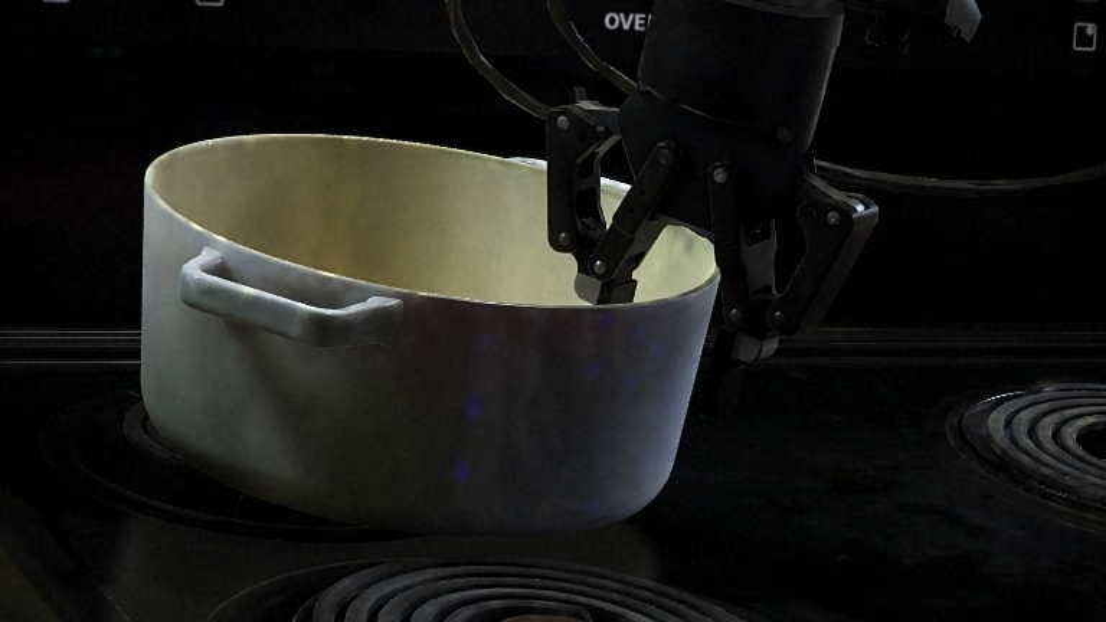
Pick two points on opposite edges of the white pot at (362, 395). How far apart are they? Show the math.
Physical size: about 22.8 cm
Opposite edges: (142, 300), (695, 376)
Size in pixels = sqrt((695 - 142)^2 + (376 - 300)^2) = 558 px
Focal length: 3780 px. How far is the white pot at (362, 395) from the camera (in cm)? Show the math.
Distance = focal length * physical size / size in pixels = 3780 * 22.8 / 558 = 154.5 cm
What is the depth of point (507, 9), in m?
1.768
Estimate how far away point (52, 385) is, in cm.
168.7
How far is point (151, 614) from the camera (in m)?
1.433
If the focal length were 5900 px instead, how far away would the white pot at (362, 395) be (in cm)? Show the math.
Distance = focal length * physical size / size in pixels = 5900 * 22.8 / 558 = 241.1 cm
